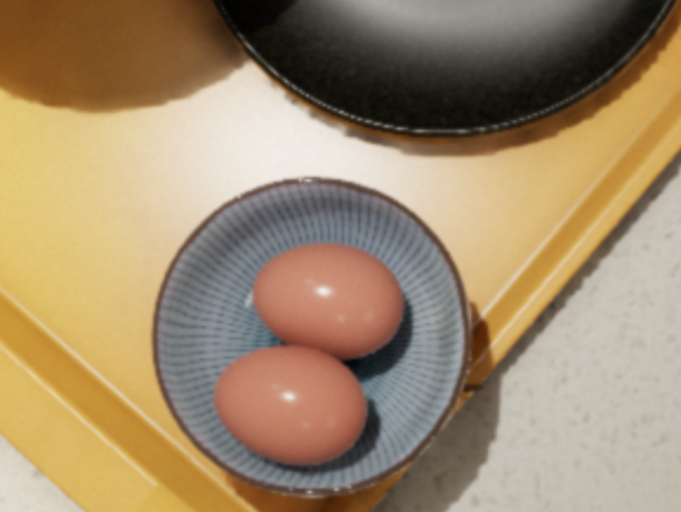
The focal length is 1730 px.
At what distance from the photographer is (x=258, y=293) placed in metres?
0.65

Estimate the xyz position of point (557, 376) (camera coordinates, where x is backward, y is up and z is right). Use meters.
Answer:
(-0.687, -0.047, 0.084)

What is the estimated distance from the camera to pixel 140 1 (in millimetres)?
719

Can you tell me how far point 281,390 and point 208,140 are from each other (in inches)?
5.20

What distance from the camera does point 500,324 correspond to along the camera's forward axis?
2.223 feet

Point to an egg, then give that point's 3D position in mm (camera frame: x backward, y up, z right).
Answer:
(368,300), at (-640, -16, 10)

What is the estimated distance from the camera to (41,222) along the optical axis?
2.330 feet

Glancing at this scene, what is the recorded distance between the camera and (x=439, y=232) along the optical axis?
695 mm

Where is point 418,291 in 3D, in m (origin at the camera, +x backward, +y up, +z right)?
(-0.667, -0.014, 0.029)

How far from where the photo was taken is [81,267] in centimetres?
70.6

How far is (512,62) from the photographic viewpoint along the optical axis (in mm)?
692

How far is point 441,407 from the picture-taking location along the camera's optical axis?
63.7 cm

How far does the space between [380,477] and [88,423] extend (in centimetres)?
12.4

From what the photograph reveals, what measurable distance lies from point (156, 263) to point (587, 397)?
0.18 meters

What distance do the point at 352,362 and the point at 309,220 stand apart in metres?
0.06
